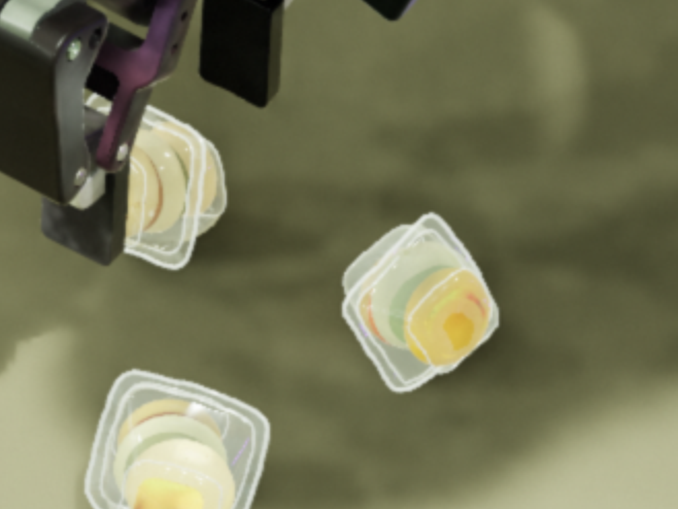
Prompt: what is distance of the packaged food located at (x=143, y=462) to the camera
Answer in cm.
Response: About 117 cm.

Prompt: is the camera less than 200 cm away from the point at (x=238, y=398)
Response: Yes.

Prompt: How far does the point at (x=602, y=118) lie from the point of view of this shot in cm?
Response: About 130 cm.

Prompt: What's the depth to the point at (x=553, y=184) in cm?
Response: About 128 cm.

Prompt: How far does the point at (x=238, y=382) lie from the point of view of this shot in cm?
Response: About 123 cm.

Prompt: Find the distance between the point at (x=571, y=456) and the camera. Answer in cm.
Response: About 122 cm.

Prompt: If you stretched a string from the packaged food located at (x=143, y=462) straight to the point at (x=555, y=421), how long would it be in cm?
Response: About 12 cm.

